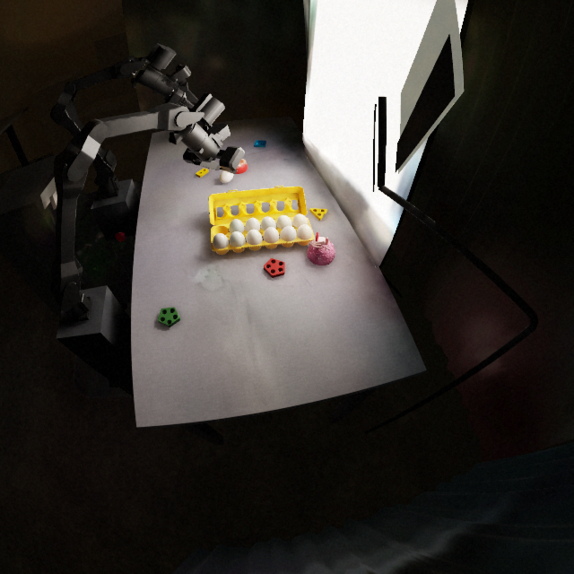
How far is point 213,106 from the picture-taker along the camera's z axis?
0.594 meters

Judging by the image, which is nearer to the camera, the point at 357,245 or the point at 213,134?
the point at 213,134

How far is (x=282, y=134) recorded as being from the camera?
1.172 m

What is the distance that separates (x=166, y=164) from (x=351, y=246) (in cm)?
76.0

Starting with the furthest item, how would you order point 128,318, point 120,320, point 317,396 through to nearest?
point 128,318 → point 120,320 → point 317,396

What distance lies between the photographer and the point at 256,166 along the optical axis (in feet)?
3.301

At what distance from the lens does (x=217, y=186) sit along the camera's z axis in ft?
3.040

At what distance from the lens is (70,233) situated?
19.40 inches

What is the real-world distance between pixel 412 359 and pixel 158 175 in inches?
39.55

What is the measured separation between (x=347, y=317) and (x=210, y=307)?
0.313m

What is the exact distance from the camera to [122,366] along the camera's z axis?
30.45 inches

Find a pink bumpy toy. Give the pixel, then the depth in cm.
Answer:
(323, 249), 72.5 cm

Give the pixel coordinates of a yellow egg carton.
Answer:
(273,195)

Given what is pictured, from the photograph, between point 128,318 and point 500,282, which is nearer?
point 500,282

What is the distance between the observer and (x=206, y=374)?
0.572 meters

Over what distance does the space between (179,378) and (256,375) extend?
0.157 m

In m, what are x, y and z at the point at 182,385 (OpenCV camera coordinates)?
(-0.210, 0.198, 0.555)

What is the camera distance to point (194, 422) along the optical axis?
0.516m

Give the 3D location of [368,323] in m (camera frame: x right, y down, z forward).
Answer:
(0.184, 0.083, 0.658)
